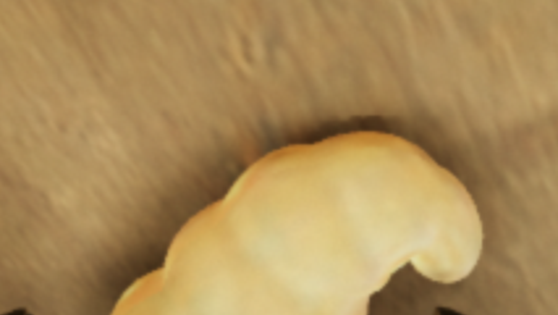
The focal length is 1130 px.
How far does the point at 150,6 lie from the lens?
135 mm

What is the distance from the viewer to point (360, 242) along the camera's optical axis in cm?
13.3

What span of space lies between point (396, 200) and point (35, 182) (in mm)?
48

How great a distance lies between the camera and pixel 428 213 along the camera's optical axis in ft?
0.45

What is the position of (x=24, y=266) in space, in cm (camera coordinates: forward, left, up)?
(15.6, 3.5, -1.5)

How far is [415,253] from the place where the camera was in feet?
0.45

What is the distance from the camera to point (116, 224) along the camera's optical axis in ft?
0.50

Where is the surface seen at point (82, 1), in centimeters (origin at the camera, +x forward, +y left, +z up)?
(13.4, 2.4, 1.9)

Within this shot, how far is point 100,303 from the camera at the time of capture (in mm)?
160

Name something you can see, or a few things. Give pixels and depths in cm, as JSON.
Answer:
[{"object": "toy croissant", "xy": [263, 308], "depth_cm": 13.4}]

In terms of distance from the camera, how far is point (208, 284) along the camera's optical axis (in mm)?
136

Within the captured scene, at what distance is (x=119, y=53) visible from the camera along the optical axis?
138 millimetres
